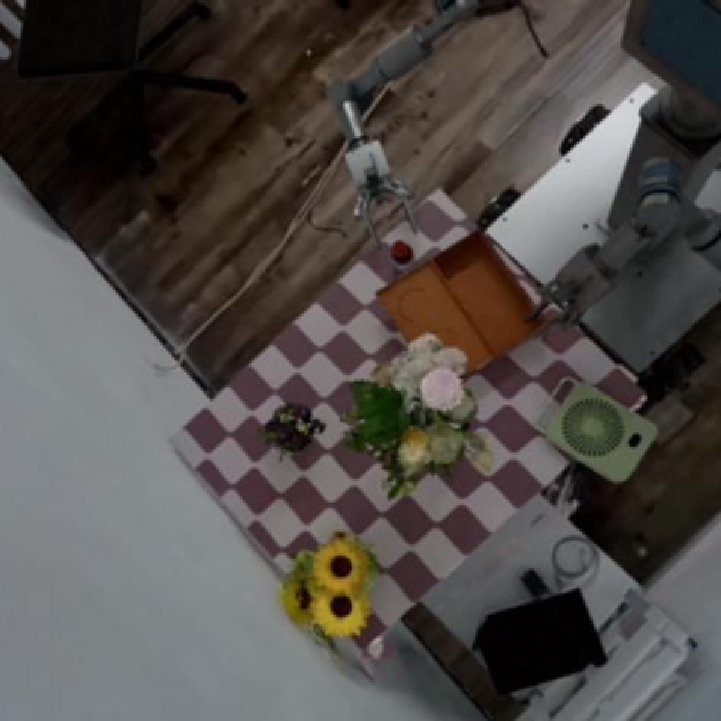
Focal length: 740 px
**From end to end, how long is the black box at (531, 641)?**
About 25 centimeters, I think.

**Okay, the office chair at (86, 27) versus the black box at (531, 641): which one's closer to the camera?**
Closer: the black box

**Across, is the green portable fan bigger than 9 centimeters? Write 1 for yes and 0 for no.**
1

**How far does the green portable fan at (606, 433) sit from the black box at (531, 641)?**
It comes to 55 centimeters.

